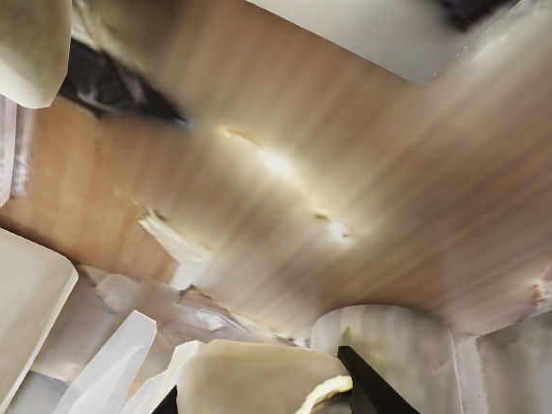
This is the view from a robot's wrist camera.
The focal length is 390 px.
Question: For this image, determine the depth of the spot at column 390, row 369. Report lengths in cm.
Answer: Looks like 14.4 centimetres.

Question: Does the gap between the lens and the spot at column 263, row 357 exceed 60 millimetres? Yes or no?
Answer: yes

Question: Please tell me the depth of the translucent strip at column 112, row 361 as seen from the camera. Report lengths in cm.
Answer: Close to 15.6 centimetres.

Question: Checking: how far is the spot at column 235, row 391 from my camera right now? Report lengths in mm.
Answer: About 72 millimetres from the camera.

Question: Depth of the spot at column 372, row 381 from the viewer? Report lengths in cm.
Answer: Maybe 8.1 centimetres.

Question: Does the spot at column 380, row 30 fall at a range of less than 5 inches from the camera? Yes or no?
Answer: yes

